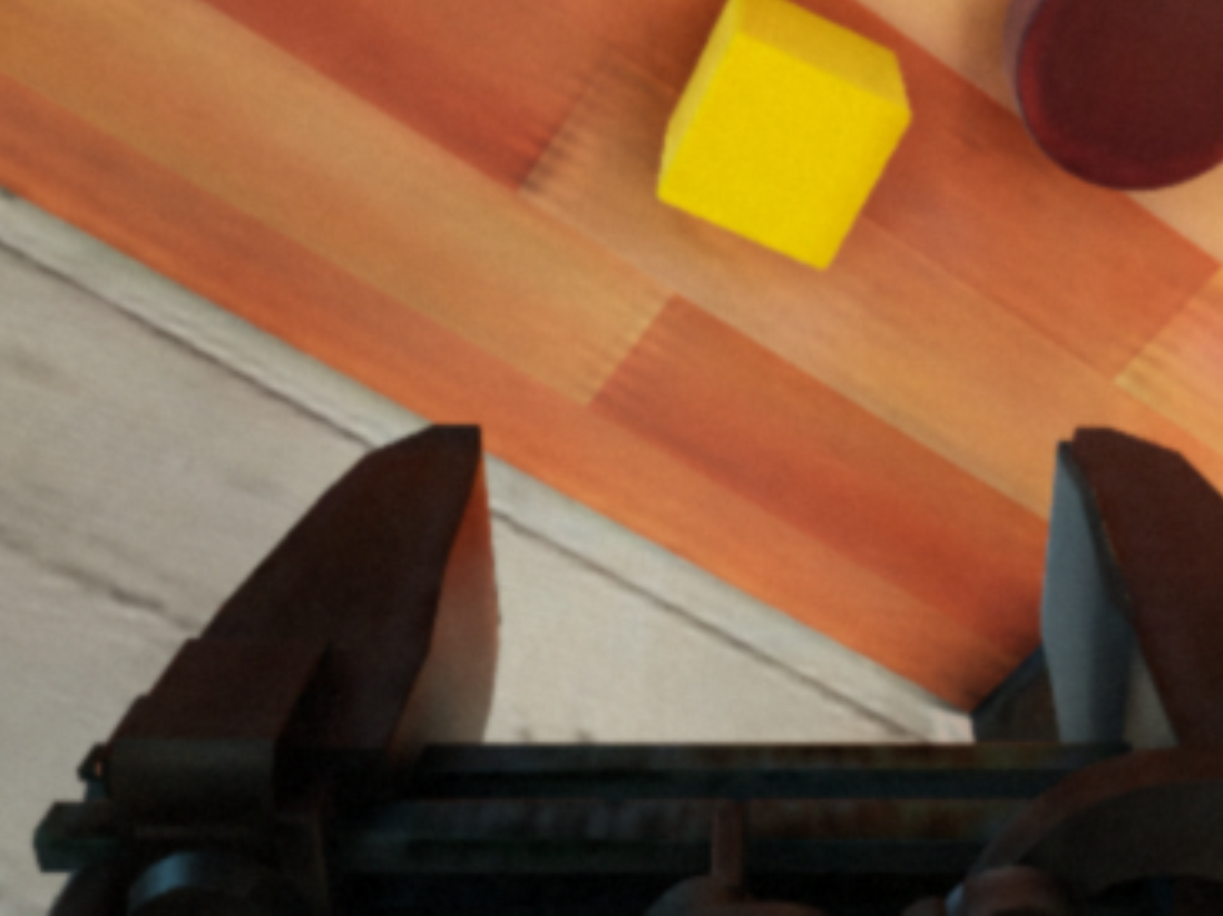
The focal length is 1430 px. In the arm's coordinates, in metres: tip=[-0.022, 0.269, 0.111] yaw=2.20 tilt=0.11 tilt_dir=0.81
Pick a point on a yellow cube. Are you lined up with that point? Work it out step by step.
Yellow cube: at (776, 88)
Going straight down, the gripper lands at: (771, 220)
Gap right in the picture ≈ 0.001 m
Gap up in the picture ≈ 0.020 m
Picture right, in the arm's axes = (cos(yaw), sin(yaw)) = (cos(2.20), sin(2.20)) = (-0.589, 0.808)
Picture up, in the arm's axes = (-sin(yaw), cos(yaw)) = (-0.808, -0.589)
Move = gap right * picture right + gap up * picture up = 0.001 * (-0.589, 0.808) + 0.020 * (-0.808, -0.589) = (-0.017, -0.011) m
New position = tip + move = (-0.022, 0.269) + (-0.017, -0.011) = (-0.039, 0.258) m
Length of the move = sqrt((-0.017)^2 + (-0.011)^2) = 0.02025 m
Lined up (within 0.02 m)? 0.02025 >= 0.02, so no
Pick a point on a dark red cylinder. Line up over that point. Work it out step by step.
Dark red cylinder: at (1177, 8)
Going straight down, the gripper lands at: (771, 220)
Gap right in the picture ≈ 0.060 m
Gap up in the picture ≈ 0.028 m
Picture right, in the arm's axes = (cos(yaw), sin(yaw)) = (cos(2.20), sin(2.20)) = (-0.589, 0.808)
Picture up, in the arm's axes = (-sin(yaw), cos(yaw)) = (-0.808, -0.589)
Move = gap right * picture right + gap up * picture up = 0.060 * (-0.589, 0.808) + 0.028 * (-0.808, -0.589) = (-0.058, 0.032) m
New position = tip + move = (-0.022, 0.269) + (-0.058, 0.032) = (-0.080, 0.301) m
Length of the move = sqrt((-0.058)^2 + 0.032^2) = 0.066 m
Already lined up (within 0.02 m)? 0.066 >= 0.02, so no
